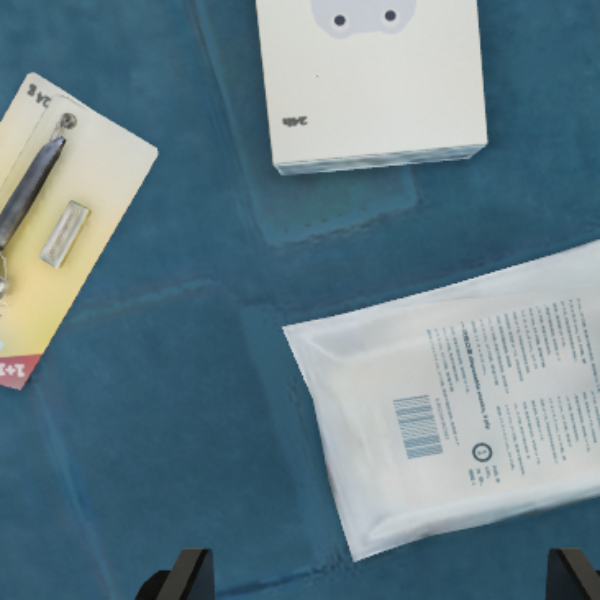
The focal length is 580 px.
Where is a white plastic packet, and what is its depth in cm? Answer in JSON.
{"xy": [422, 400], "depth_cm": 37.6}
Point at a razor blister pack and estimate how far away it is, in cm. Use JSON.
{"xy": [0, 289], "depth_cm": 35.4}
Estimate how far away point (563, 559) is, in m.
0.138
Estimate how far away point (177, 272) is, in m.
0.372
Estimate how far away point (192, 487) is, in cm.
38.8
